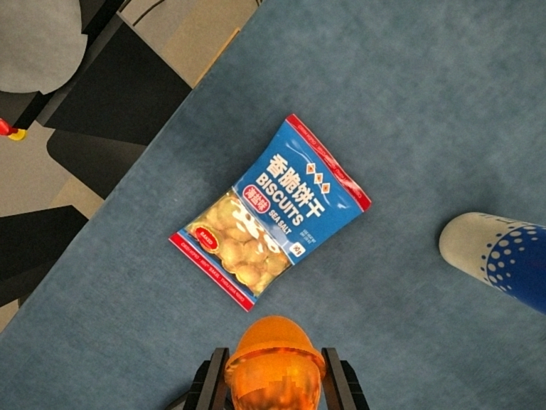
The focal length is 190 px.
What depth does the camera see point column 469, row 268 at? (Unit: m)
In this image, the depth of point column 469, row 268 is roughly 0.185 m.
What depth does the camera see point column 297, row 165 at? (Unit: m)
In this image, the depth of point column 297, row 165 is roughly 0.181 m.
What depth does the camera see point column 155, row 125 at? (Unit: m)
In this image, the depth of point column 155, row 125 is roughly 0.343 m.
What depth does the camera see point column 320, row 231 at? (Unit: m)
In this image, the depth of point column 320, row 231 is roughly 0.193 m.
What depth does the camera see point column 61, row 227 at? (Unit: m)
In this image, the depth of point column 61, row 227 is roughly 0.504 m.
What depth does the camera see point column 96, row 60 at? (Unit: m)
In this image, the depth of point column 96, row 60 is roughly 0.195 m.
